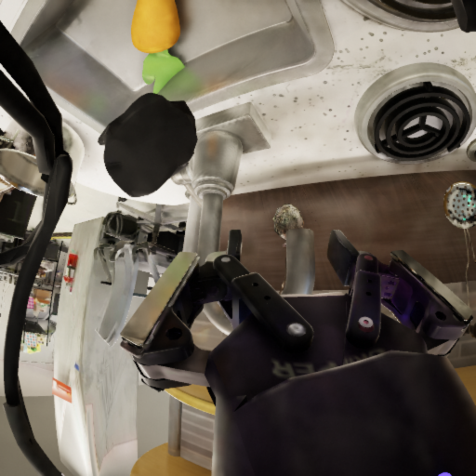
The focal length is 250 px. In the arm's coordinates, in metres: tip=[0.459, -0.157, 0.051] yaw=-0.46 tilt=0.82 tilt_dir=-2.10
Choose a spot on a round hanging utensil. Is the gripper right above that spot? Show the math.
Round hanging utensil: at (455, 191)
Spot straight below the gripper: (284, 113)
Error right in the image ≈ 0.176 m
Error up in the image ≈ 0.008 m, after correcting for the viewing angle (in raw pixels, the point is below the landing spot)
Image right, in the arm's axes = (cos(yaw), sin(yaw)) = (cos(-0.46), sin(-0.46)) = (0.896, -0.444)
Image up, in the arm's axes = (-sin(yaw), cos(yaw)) = (0.444, 0.896)
Move = error right × image right + error up × image up = 0.176 × (0.896, -0.444) + 0.008 × (0.444, 0.896) = (0.161, -0.071) m
New position = tip + move = (0.459, -0.157) + (0.161, -0.071) = (0.620, -0.228) m
Distance to move = √(0.161² + (-0.071)²) = 0.176 m
Lined up (within 0.02 m)? 0.176 ≥ 0.02, so no
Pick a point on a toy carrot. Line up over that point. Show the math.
Toy carrot: at (158, 37)
Spot straight below the gripper: (284, 113)
Error right in the image ≈ -0.112 m
Error up in the image ≈ 0.070 m
Image right, in the arm's axes = (cos(yaw), sin(yaw)) = (cos(-0.46), sin(-0.46)) = (0.896, -0.444)
Image up, in the arm's axes = (-sin(yaw), cos(yaw)) = (0.444, 0.896)
Move = error right × image right + error up × image up = -0.112 × (0.896, -0.444) + 0.070 × (0.444, 0.896) = (-0.069, 0.112) m
New position = tip + move = (0.459, -0.157) + (-0.069, 0.112) = (0.390, -0.045) m
Distance to move = √((-0.069)² + 0.112²) = 0.132 m
Already lined up (within 0.02 m)? 0.132 ≥ 0.02, so no
